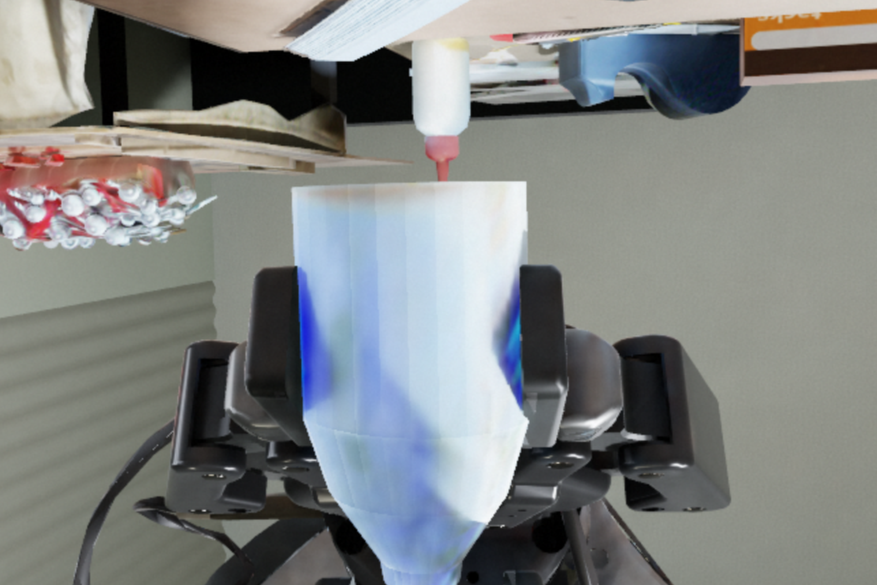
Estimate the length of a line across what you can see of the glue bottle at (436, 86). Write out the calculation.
Actual size ≈ 5.0 cm
Edges: (413, 87), (468, 86)
Apparent size = √((468 - 413)² + (87 - 86)²) = 55 px
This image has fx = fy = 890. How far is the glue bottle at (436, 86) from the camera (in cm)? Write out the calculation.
Depth = focal length × actual size / apparent size = 890 × 5.0 / 55 = 80.9 cm
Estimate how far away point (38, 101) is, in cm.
91.0
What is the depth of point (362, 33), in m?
0.480
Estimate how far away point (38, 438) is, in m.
1.903
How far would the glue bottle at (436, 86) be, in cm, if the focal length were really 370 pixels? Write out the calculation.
Depth = focal length × actual size / apparent size = 370 × 5.0 / 55 = 33.6 cm
